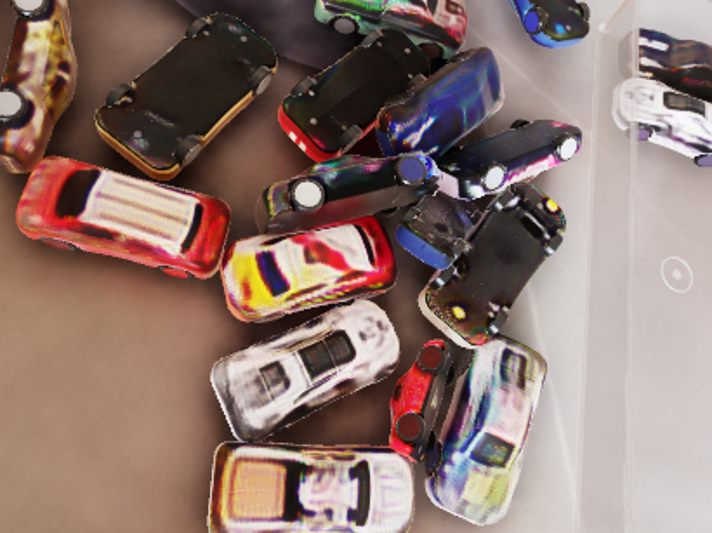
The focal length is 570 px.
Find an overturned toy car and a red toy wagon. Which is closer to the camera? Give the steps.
Overturned toy car: at (332, 94), depth ≈ 21.8 cm
Red toy wagon: at (125, 205), depth ≈ 18.0 cm
Compare the depths: 18.0 < 21.8
Closer: red toy wagon
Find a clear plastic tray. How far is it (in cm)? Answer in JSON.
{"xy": [711, 514], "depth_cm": 22.5}
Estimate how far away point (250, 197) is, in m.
0.219
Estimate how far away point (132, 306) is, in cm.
19.6
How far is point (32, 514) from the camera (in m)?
0.171
